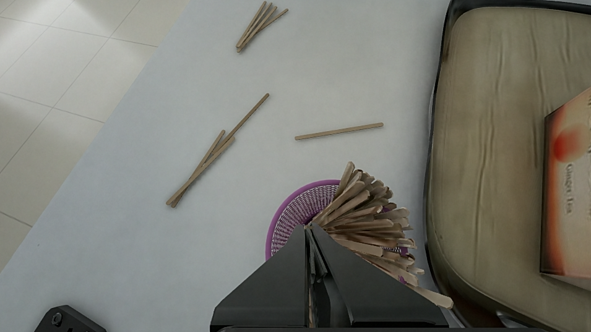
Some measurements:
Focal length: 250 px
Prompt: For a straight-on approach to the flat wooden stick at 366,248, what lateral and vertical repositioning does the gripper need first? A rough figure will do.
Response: right by 4cm, down by 3cm

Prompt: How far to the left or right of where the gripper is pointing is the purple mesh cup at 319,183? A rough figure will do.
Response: right by 1cm

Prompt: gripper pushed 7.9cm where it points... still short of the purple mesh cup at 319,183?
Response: no

